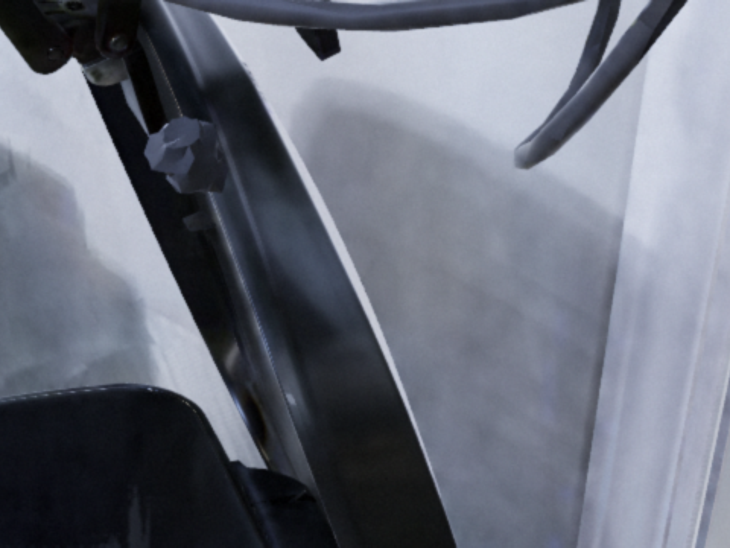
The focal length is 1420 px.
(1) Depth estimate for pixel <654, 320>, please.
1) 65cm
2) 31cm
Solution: 1) 65cm
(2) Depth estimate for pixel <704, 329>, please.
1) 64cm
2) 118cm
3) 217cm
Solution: 1) 64cm
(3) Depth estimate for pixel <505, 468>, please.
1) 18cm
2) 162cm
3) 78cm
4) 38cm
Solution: 3) 78cm
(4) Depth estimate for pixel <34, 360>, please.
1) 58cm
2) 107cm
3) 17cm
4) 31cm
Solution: 2) 107cm
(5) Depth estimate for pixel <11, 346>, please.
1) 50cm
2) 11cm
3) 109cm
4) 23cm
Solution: 3) 109cm
